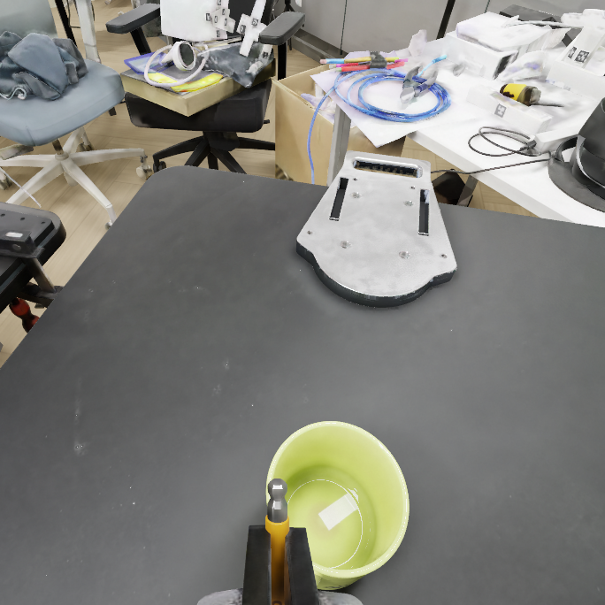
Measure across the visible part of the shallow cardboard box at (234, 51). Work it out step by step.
Actual size ≈ 43.7 cm
Edge pixels: (161, 17), (275, 71)
Size in the image = √((275 - 161)² + (71 - 17)²) = 126 px
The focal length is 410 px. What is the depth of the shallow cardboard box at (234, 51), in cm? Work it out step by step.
Distance from the camera = focal length × actual size / size in the image = 410 × 43.7 / 126 = 142.2 cm
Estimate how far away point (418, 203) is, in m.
0.546
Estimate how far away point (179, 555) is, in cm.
30.6
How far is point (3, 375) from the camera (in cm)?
40.6
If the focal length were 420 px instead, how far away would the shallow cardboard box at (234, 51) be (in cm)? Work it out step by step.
Distance from the camera = focal length × actual size / size in the image = 420 × 43.7 / 126 = 145.7 cm
